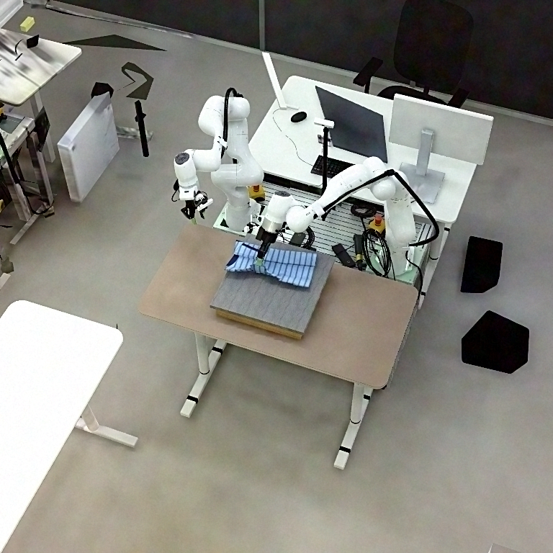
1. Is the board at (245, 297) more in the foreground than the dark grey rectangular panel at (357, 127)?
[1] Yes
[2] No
1
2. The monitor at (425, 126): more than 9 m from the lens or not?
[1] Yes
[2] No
2
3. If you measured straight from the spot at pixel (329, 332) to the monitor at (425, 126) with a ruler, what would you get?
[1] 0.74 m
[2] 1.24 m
2
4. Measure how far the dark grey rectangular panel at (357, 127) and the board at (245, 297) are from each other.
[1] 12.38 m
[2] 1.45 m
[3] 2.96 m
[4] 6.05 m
2
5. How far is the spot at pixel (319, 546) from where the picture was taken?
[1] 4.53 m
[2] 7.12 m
1
